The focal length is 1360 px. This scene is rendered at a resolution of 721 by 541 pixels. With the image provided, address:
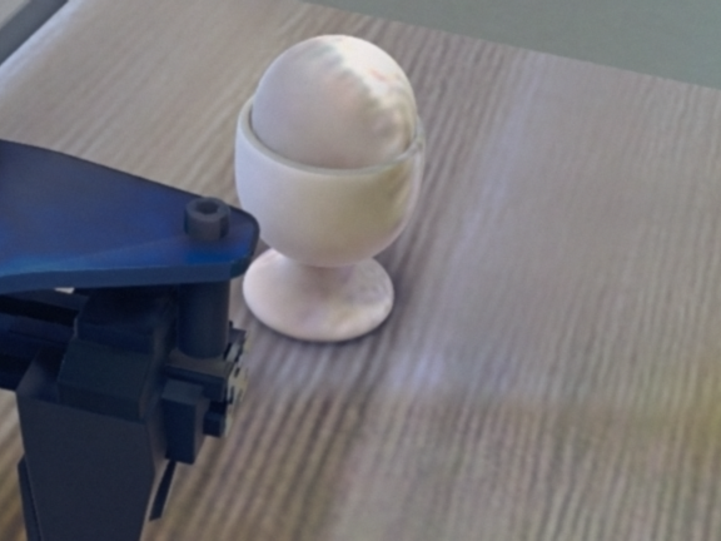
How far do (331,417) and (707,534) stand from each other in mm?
96

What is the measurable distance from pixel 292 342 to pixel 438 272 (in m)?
0.055

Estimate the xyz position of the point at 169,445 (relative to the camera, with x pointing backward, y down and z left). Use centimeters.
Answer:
(-16.9, 2.2, 2.4)

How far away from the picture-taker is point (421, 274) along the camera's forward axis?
396mm

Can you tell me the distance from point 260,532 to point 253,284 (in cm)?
8.4

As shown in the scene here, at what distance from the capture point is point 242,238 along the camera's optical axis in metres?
0.160

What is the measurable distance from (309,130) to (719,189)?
17.7 centimetres

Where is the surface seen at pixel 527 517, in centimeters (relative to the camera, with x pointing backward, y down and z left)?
(-32.4, 5.9, -4.0)

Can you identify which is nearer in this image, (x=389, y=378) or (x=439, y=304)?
(x=389, y=378)

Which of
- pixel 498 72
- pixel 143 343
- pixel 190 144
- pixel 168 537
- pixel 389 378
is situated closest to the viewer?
pixel 143 343

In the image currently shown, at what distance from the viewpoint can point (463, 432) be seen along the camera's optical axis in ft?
1.133

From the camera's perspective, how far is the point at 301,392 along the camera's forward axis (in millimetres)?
351

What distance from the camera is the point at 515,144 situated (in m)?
0.457

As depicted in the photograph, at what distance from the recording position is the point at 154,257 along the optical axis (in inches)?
6.10

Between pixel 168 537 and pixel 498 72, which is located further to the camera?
pixel 498 72

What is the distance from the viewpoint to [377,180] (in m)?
0.333

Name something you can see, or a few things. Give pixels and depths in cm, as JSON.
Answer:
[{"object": "egg cup", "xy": [331, 289], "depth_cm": 36.7}]

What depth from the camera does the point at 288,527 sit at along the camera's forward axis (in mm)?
314
